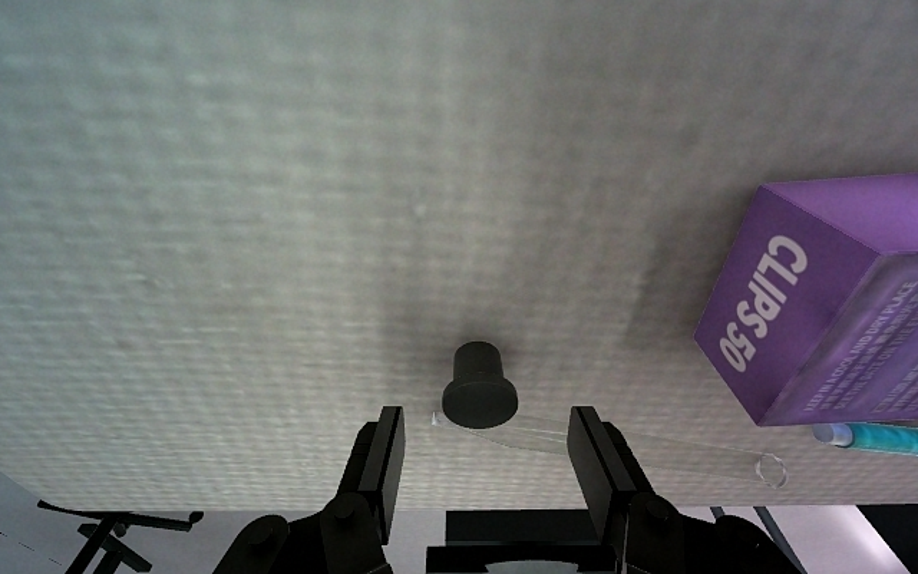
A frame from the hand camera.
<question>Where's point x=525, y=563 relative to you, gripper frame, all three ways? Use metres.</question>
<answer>right: 0.041 meters, down: 0.206 meters and forward: 0.081 meters</answer>
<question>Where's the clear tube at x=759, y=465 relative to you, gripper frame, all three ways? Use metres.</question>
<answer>right: 0.156 meters, down: 0.069 meters and forward: 0.047 meters</answer>
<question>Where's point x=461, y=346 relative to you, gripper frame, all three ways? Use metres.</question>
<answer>left: 0.009 meters, up: 0.014 meters and forward: 0.034 meters</answer>
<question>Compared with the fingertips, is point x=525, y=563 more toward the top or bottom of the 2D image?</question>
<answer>bottom</answer>
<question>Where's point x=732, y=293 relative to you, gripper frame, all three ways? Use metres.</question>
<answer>right: 0.090 meters, up: 0.047 meters and forward: 0.017 meters</answer>
